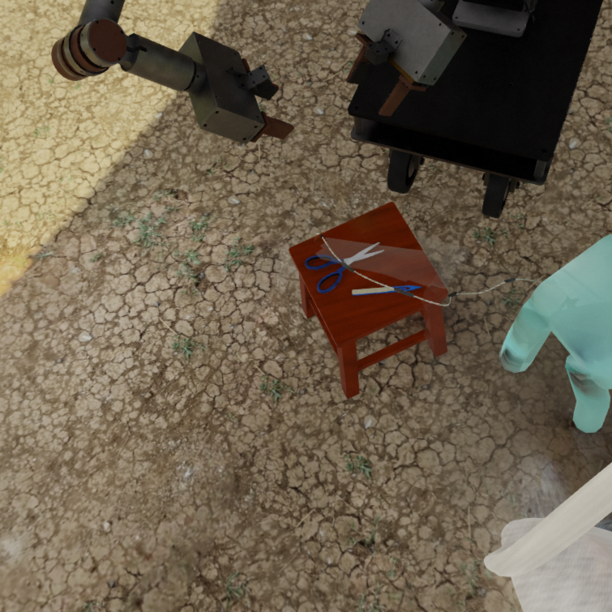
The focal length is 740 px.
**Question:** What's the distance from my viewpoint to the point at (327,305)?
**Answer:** 1.57m

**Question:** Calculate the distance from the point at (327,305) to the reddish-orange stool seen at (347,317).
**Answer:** 0.05m

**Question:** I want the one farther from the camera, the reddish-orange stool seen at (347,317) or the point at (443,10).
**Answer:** the point at (443,10)

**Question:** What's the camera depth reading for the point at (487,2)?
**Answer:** 1.73m

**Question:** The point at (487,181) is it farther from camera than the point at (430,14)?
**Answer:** yes

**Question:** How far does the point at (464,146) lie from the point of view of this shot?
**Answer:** 1.74m

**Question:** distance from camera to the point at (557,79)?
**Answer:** 1.67m

